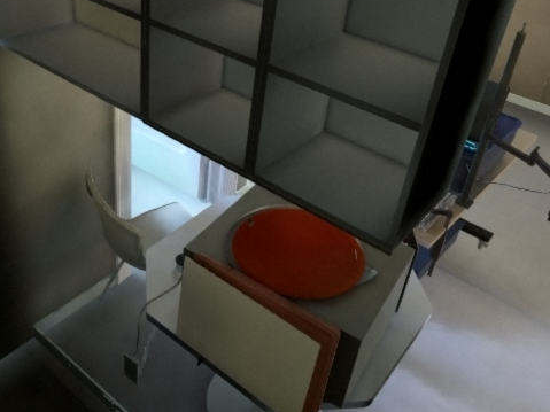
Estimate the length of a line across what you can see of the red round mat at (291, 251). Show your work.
Real span ≈ 37.4 cm
Edges: (241, 224), (353, 285)
Span in pixels = sqrt((353 - 241)^2 + (285 - 224)^2) = 128 px
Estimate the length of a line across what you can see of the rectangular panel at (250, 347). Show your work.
Real span ≈ 44.5 cm
Edges: (179, 299), (308, 386)
Span in pixels = sqrt((308 - 179)^2 + (386 - 299)^2) = 156 px
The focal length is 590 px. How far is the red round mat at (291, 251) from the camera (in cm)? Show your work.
Depth = focal length * real span / span in pixels = 590 * 37.4 / 128 = 172.4 cm
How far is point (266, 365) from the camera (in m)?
1.568
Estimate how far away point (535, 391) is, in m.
2.568
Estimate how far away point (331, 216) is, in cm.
122.2
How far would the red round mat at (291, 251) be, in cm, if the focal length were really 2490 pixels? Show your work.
Depth = focal length * real span / span in pixels = 2490 * 37.4 / 128 = 727.5 cm
